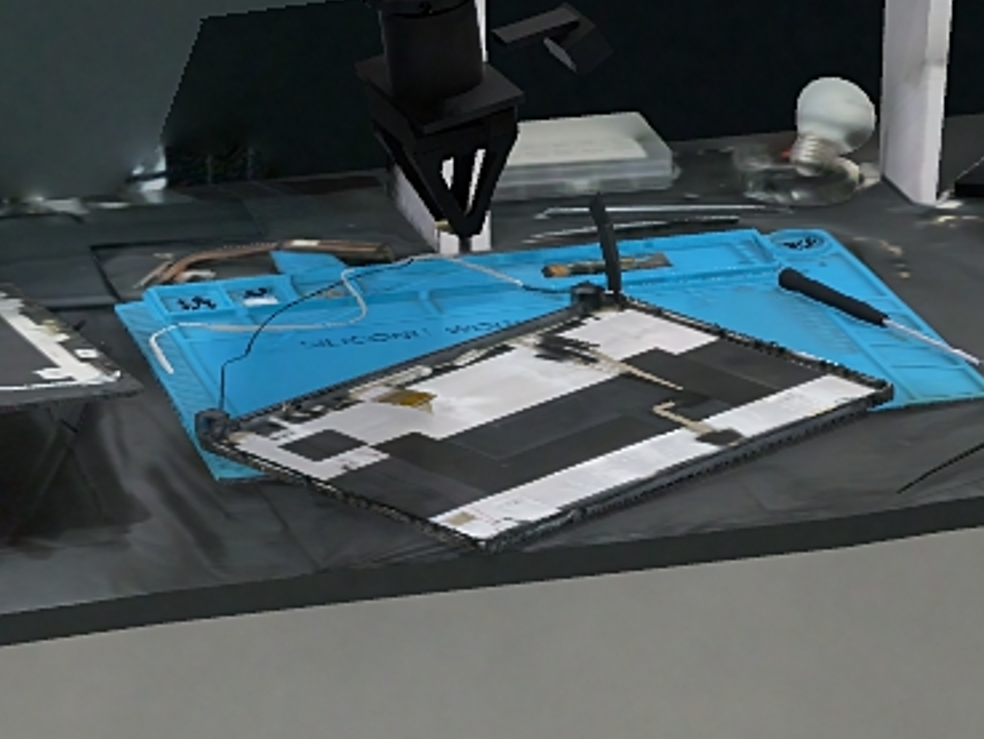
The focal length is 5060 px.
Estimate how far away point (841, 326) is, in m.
2.973
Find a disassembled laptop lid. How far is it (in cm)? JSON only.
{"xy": [572, 404], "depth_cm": 284.7}
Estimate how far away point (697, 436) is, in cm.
280.3
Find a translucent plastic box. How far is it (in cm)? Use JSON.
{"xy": [556, 161], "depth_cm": 319.6}
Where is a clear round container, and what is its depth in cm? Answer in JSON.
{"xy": [758, 177], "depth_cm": 319.9}
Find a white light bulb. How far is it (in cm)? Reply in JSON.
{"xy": [836, 126], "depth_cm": 320.7}
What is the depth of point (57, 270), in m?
3.056
